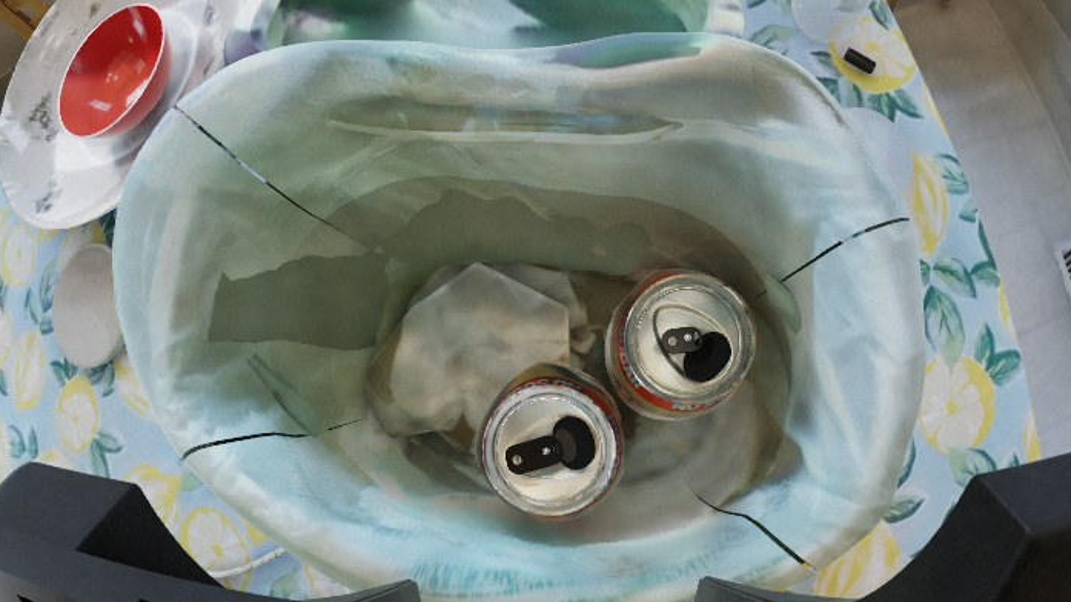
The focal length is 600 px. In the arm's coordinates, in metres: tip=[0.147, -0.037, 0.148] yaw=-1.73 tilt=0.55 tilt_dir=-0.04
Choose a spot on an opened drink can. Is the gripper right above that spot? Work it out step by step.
Opened drink can: pixel (704, 332)
Going straight down, the gripper lands at: (575, 517)
Error right in the picture ~ 0.054 m
Error up in the picture ~ 0.079 m
Picture right, in the arm's axes = (cos(yaw), sin(yaw)) = (cos(-1.73), sin(-1.73)) = (-0.159, -0.987)
Picture up, in the arm's axes = (-sin(yaw), cos(yaw)) = (0.987, -0.159)
Move = error right * picture right + error up * picture up = 0.054 * (-0.159, -0.987) + 0.079 * (0.987, -0.159) = (0.069, -0.066) m
Target = tip + move = (0.147, -0.037) + (0.069, -0.066) = (0.216, -0.103) m
Distance to move = sqrt(0.069**2 + (-0.066)**2) = 0.095 m
Lined up (within 0.02 m)? 0.095 >= 0.02, so no
